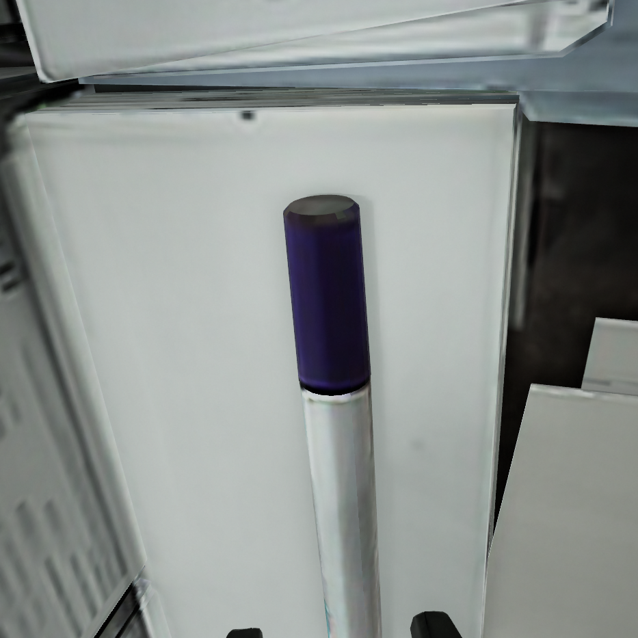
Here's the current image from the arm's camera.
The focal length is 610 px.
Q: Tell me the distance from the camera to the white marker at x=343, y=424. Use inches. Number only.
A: 4.2
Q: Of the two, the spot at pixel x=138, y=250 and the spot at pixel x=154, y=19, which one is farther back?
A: spot at pixel x=138, y=250
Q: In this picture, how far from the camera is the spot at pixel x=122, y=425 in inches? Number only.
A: 5.7
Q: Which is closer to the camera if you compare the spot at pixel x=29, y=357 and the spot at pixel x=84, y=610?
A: spot at pixel x=29, y=357
